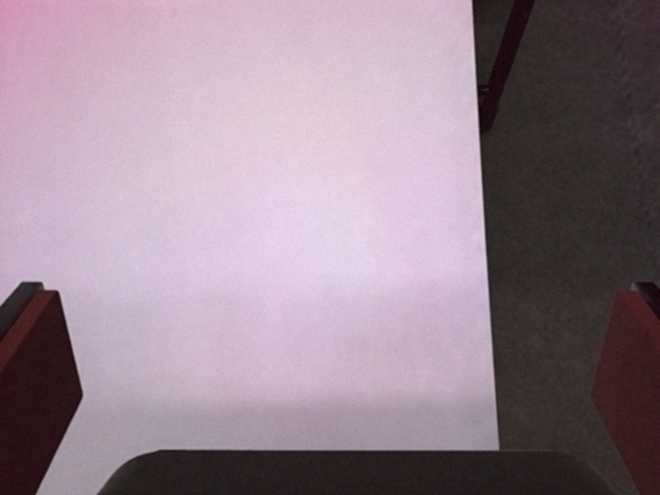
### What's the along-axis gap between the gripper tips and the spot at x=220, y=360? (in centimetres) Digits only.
7.0

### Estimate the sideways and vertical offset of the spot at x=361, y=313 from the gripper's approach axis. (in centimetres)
0.9 to the right / 5.0 down

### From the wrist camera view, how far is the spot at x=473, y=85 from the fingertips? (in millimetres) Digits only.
156

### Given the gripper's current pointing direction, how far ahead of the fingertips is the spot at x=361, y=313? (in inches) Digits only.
3.2

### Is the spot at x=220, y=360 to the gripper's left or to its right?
left

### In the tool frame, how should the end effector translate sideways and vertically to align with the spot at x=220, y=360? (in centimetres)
3.5 to the left / 6.0 down

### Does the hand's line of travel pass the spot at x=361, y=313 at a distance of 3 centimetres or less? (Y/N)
N.

